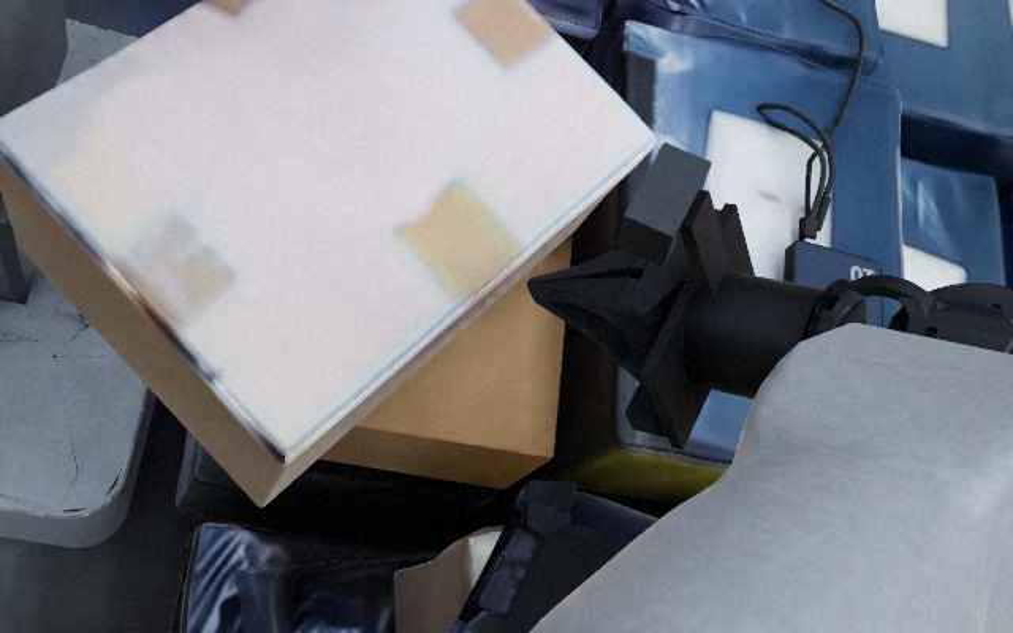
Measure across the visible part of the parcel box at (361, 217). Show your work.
Actual span ≈ 23.6 cm
Endpoints: (179, 14), (462, 330)
Span in pixels = sqrt((462 - 179)^2 + (330 - 14)^2) = 424 px
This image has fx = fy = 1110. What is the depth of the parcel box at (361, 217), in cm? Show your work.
Distance = focal length * actual span / span in pixels = 1110 * 23.6 / 424 = 61.8 cm
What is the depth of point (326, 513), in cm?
102.1
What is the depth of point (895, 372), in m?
0.375
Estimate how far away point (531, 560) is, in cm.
60.8
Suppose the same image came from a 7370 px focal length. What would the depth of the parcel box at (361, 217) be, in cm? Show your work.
Distance = focal length * actual span / span in pixels = 7370 * 23.6 / 424 = 410.2 cm
